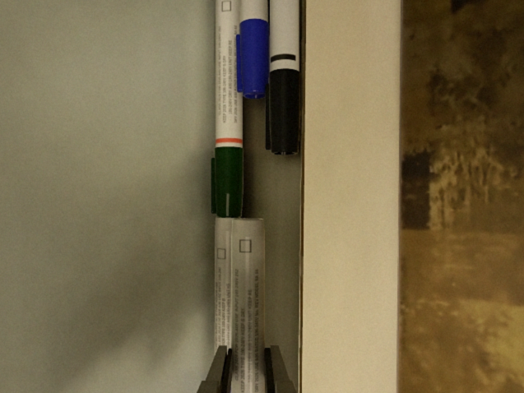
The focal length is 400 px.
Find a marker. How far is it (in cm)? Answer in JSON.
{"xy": [246, 275], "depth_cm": 18.6}
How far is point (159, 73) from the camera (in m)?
0.203
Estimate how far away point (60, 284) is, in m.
0.154
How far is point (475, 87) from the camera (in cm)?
89.7
